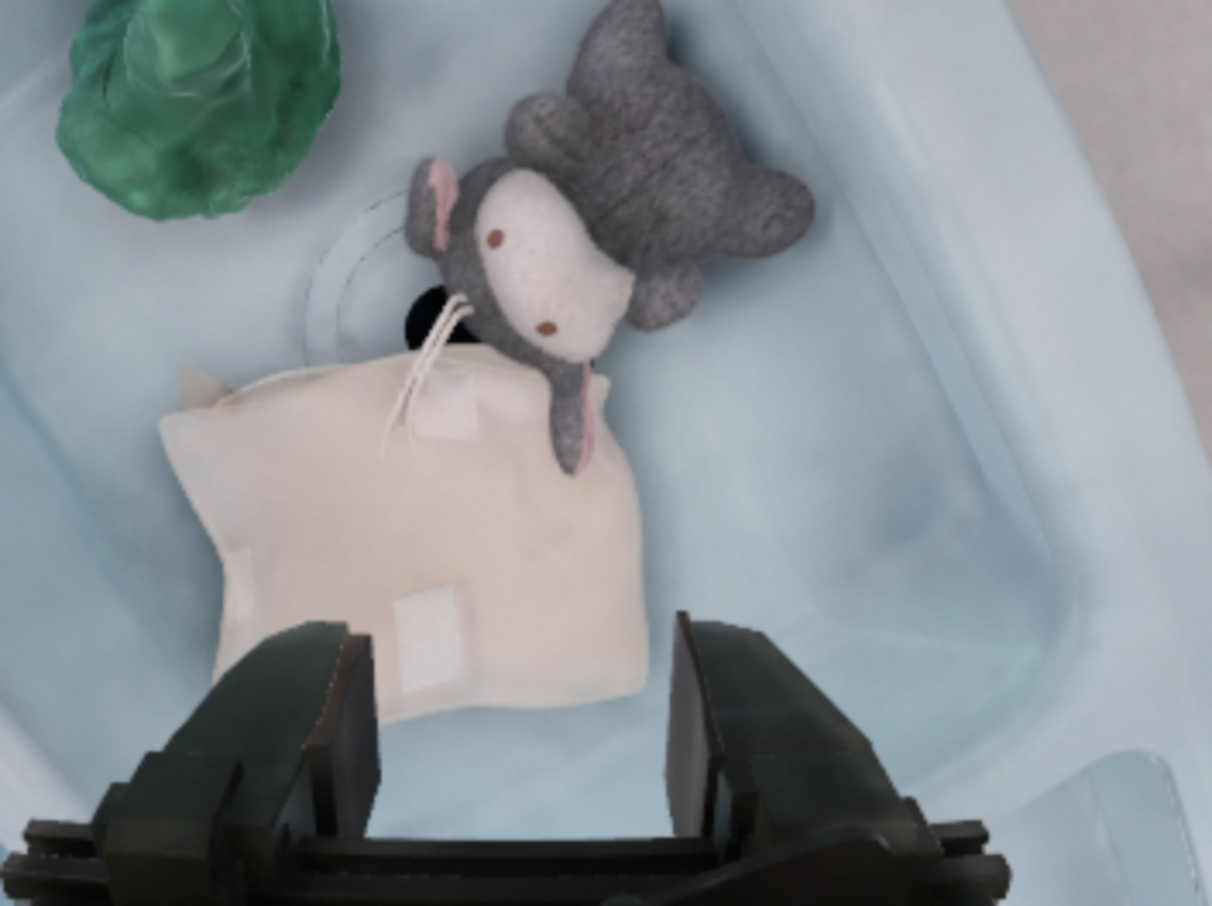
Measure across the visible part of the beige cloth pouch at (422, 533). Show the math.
Actual size: about 8.2 cm
Edge pixels: (216, 550), (641, 517)
Size in pixels = sqrt((641 - 216)^2 + (550 - 517)^2) = 426 px
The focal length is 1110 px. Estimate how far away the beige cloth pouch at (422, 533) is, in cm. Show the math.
Depth = focal length * actual size / size in pixels = 1110 * 8.2 / 426 = 21.4 cm
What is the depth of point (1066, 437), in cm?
16.2
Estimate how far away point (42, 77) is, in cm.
19.4
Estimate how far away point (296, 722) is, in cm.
11.6
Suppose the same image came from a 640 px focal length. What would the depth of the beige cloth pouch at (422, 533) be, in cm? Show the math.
Depth = focal length * actual size / size in pixels = 640 * 8.2 / 426 = 12.3 cm
